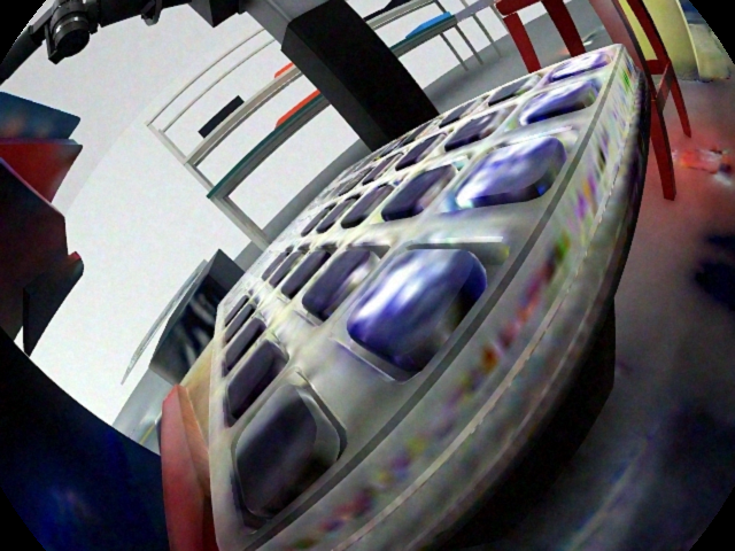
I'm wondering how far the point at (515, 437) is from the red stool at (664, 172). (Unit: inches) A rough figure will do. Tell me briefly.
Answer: That's roughly 31 inches.
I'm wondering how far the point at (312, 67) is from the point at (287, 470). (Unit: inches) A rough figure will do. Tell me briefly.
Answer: That's roughly 28 inches.
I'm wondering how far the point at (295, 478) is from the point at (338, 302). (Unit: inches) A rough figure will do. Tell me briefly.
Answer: That's roughly 3 inches.
